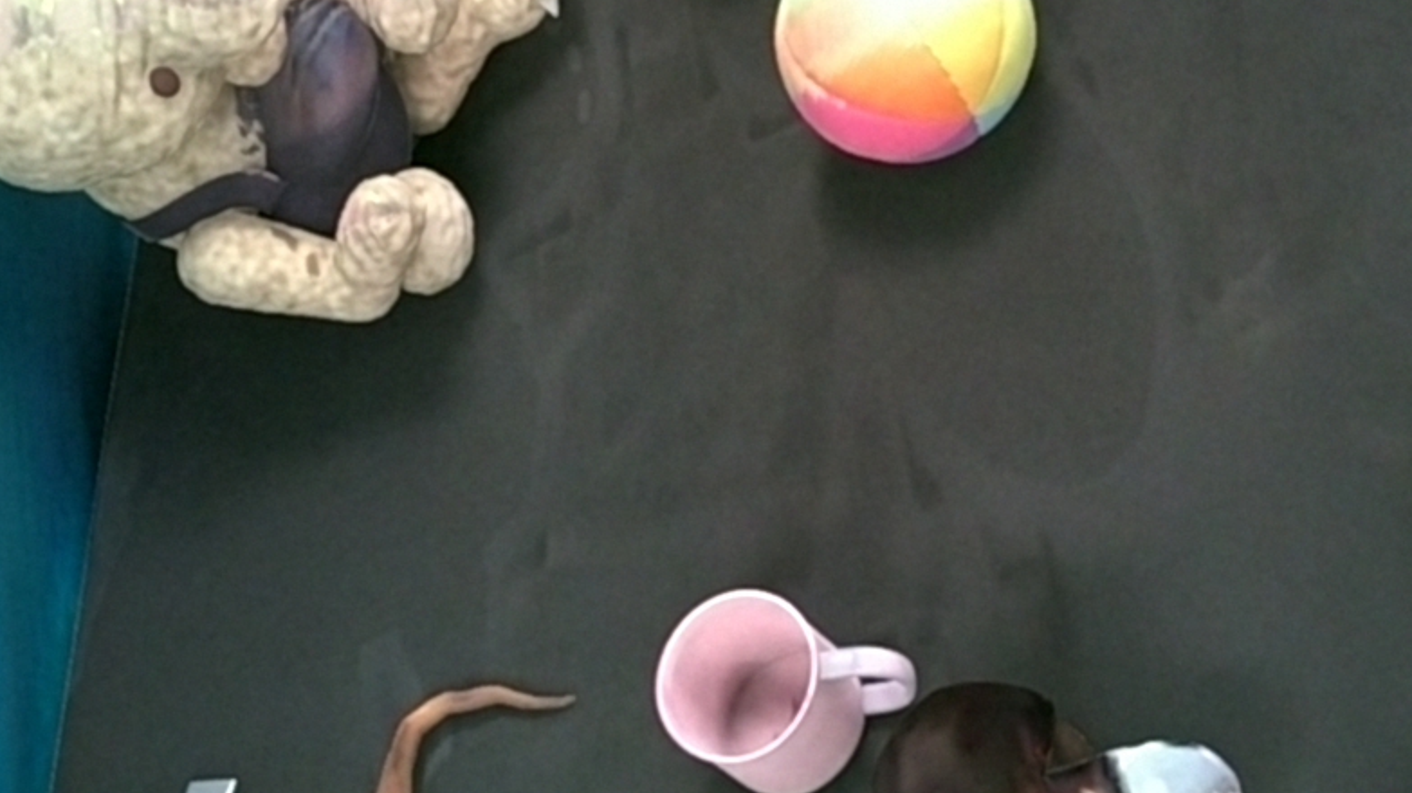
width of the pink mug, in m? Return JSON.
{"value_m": 0.09}
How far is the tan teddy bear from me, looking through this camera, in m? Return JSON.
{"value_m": 1.52}
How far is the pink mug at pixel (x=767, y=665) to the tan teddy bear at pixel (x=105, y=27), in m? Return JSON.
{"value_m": 0.38}
